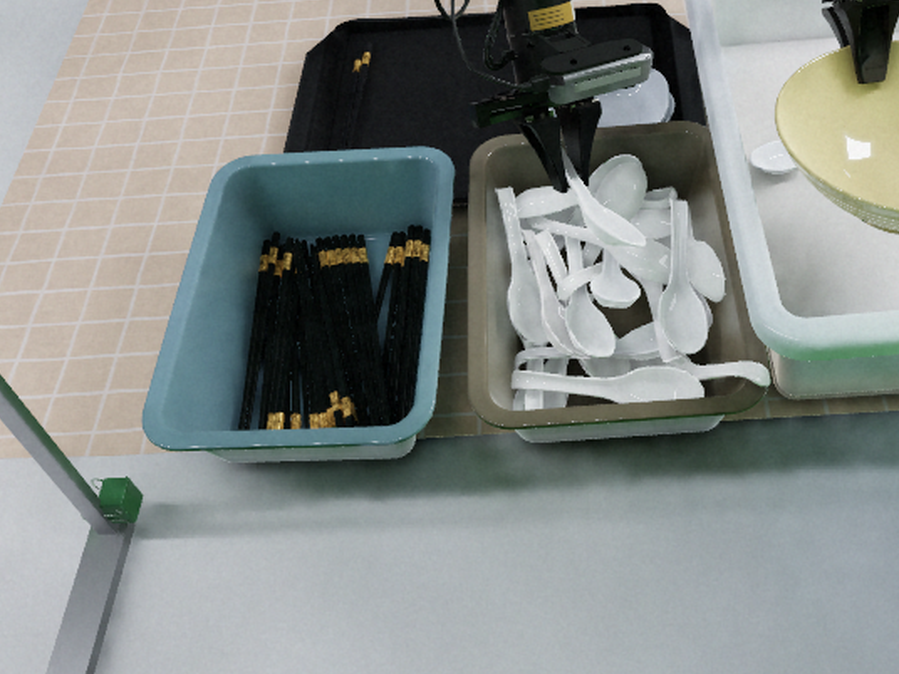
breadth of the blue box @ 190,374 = 9.0 inches
